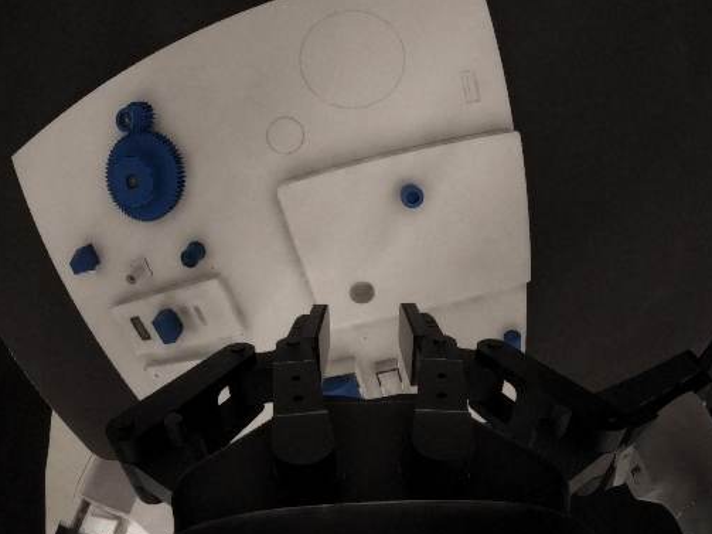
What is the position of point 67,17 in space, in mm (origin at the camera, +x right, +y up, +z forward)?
(-218, 188, 150)

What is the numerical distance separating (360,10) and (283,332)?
22.7 centimetres

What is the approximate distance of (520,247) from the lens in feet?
0.708

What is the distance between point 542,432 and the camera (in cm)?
7.5

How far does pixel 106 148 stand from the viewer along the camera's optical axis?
0.636 feet

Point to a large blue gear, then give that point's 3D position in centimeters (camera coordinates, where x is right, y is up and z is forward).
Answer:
(160, 157), at (-12.4, 6.9, 19.1)

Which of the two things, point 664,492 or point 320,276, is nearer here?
point 320,276

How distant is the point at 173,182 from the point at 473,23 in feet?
0.691

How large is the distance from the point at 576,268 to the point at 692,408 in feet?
1.126

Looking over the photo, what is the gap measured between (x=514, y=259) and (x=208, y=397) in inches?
7.99

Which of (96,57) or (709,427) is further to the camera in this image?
(709,427)

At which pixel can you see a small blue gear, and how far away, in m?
(138,115), 0.172 m

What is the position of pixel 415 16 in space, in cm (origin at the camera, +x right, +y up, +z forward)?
(3.5, 14.6, 16.6)

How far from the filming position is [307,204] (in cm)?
20.3

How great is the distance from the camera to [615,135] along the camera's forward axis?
197mm

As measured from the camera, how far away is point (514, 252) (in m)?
0.218

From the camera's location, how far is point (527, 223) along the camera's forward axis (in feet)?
0.683

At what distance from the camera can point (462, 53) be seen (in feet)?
0.574

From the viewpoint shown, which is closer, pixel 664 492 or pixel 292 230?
pixel 292 230
